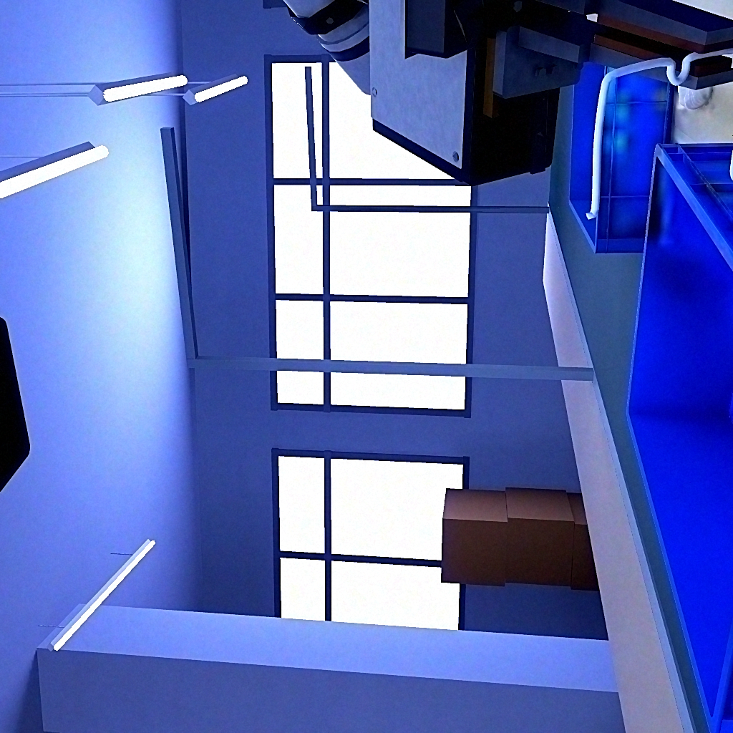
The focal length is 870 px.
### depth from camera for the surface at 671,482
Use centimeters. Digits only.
103.4

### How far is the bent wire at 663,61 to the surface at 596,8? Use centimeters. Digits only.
4.6

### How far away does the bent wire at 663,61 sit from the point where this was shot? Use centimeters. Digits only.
25.3

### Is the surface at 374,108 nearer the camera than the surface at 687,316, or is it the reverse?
surface at 374,108

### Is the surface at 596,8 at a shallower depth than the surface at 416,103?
yes

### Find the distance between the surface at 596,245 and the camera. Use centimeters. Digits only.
167.9

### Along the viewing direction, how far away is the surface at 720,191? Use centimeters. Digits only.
86.3

